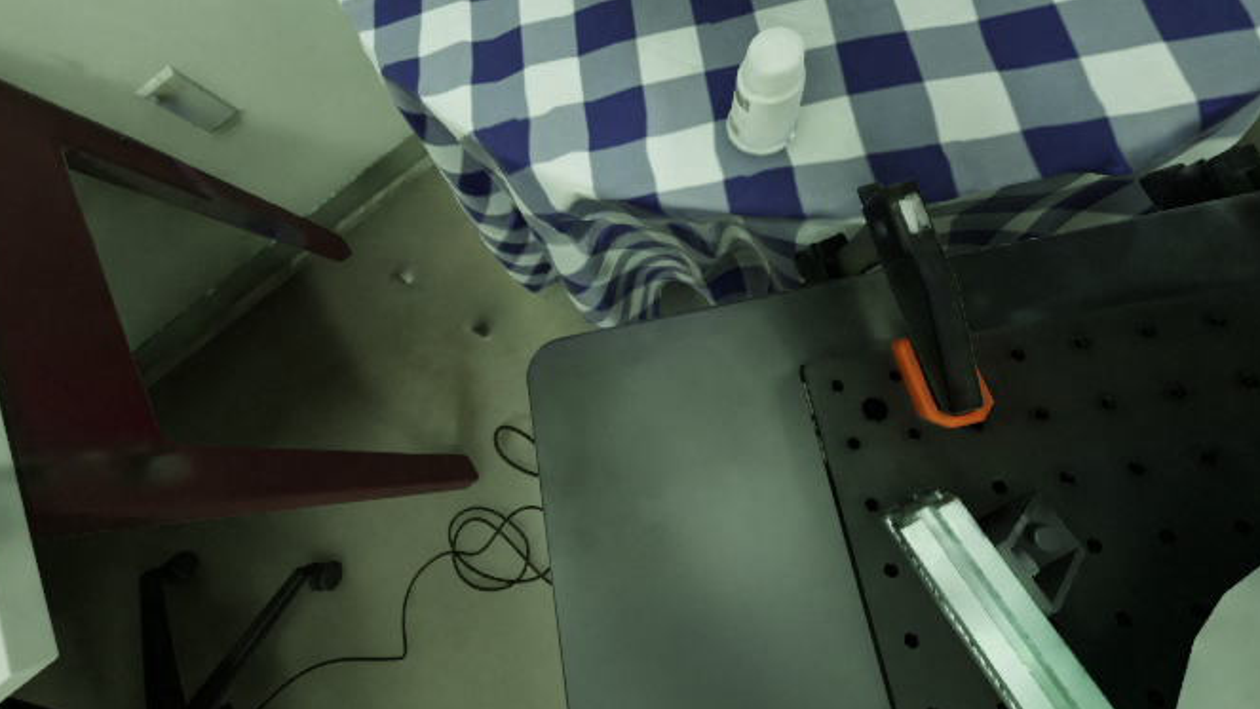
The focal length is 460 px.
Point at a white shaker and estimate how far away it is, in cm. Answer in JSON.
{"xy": [782, 48], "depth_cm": 23.8}
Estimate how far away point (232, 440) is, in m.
1.185
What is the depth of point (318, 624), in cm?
103.4
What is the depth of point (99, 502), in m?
0.433
